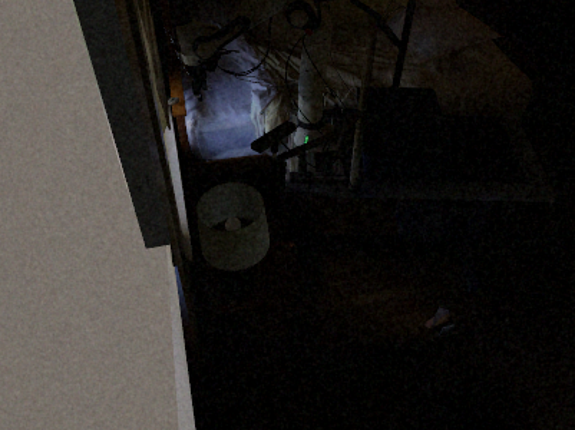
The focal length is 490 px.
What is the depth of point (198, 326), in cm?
259.1
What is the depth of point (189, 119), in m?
2.598
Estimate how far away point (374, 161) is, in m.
2.151
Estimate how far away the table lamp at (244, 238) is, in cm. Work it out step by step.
Real size ≈ 26.5 cm
Opposite edges: (200, 245), (269, 235)
Size in pixels = sqrt((269 - 200)^2 + (245 - 235)^2) = 70 px
Distance from the camera = focal length * real size / size in pixels = 490 * 26.5 / 70 = 185.5 cm
